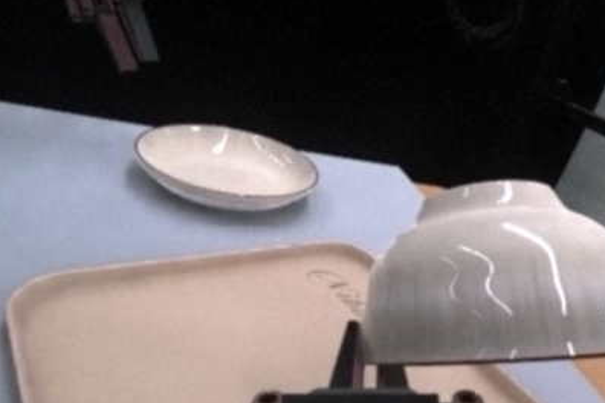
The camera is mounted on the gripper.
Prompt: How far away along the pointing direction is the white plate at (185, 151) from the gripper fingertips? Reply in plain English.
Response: About 353 mm along the axis.

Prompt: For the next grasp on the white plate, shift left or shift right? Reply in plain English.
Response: Left, that's it.

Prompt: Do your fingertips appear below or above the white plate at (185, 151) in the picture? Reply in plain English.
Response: The fingertips appear below the white plate at (185, 151) in the picture.

